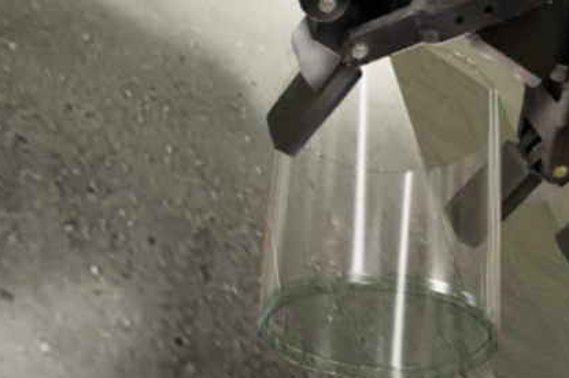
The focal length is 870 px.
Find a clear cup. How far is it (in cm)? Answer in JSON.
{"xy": [406, 208], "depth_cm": 25.1}
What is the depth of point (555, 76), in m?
0.28
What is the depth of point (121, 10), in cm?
42.0
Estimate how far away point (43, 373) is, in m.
0.25
